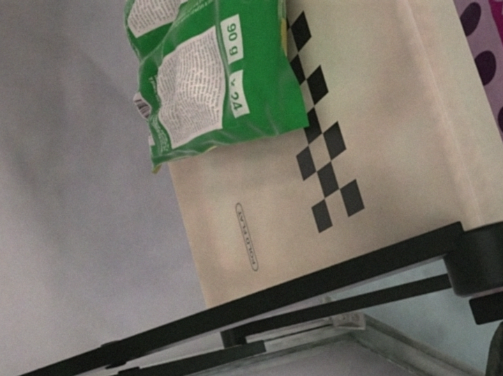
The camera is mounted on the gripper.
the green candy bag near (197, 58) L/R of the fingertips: right
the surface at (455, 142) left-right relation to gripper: right
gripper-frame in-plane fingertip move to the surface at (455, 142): right 0.089 metres / down 0.016 metres
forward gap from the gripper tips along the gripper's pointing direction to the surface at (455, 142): 0.124 metres
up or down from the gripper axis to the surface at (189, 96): down
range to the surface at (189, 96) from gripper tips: 0.231 metres
